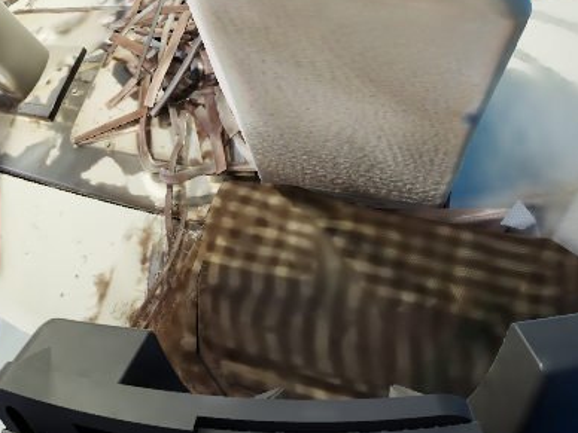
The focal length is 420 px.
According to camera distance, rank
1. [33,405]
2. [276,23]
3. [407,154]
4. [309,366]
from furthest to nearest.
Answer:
[309,366], [407,154], [276,23], [33,405]

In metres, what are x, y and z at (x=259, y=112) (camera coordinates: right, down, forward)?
(-0.015, -0.049, 0.197)

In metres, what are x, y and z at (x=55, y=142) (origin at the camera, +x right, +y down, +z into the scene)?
(-0.206, -0.058, 0.328)

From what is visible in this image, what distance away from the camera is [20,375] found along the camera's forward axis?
0.143 feet

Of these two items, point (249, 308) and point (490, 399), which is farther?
point (249, 308)

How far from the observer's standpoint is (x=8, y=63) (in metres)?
0.302

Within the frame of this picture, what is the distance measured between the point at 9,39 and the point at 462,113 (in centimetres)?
36.5

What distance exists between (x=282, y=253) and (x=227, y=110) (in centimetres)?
10.6

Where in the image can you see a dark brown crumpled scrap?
(172, 308)

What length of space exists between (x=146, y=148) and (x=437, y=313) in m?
0.227

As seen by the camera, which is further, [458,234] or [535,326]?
[458,234]

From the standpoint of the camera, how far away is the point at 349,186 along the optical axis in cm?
25.0

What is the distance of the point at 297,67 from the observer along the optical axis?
15.7 centimetres

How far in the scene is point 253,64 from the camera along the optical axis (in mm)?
161

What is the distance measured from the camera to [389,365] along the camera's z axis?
0.221m

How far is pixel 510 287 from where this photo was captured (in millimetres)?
217

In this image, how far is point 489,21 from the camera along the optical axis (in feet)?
0.342

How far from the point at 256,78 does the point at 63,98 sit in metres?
0.263
